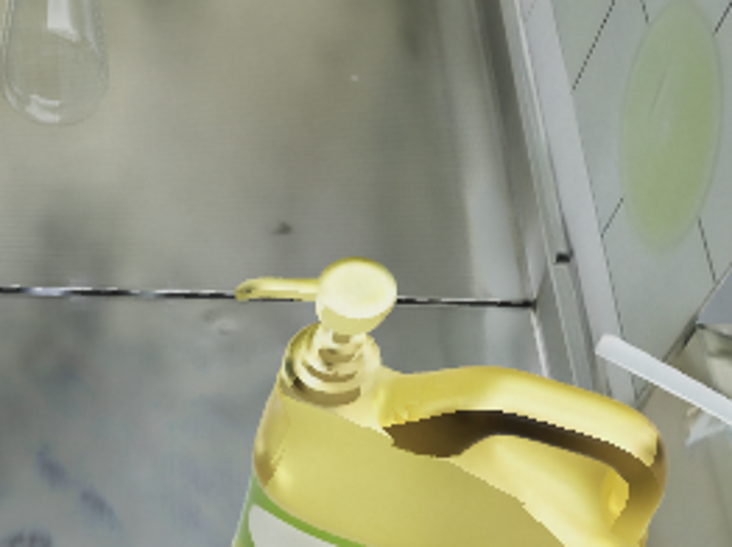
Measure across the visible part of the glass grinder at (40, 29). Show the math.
Physical size: about 5.5 cm
Endpoints: (2, 29), (106, 29)
Apparent size = 106 - 2 = 104 px
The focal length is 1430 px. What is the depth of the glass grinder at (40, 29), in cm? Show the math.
Depth = focal length * physical size / apparent size = 1430 * 5.5 / 104 = 75.6 cm
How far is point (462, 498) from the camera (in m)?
0.54
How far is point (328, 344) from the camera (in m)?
0.52
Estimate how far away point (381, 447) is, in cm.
53.0
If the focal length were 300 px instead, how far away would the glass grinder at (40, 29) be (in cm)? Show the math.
Depth = focal length * physical size / apparent size = 300 * 5.5 / 104 = 15.9 cm
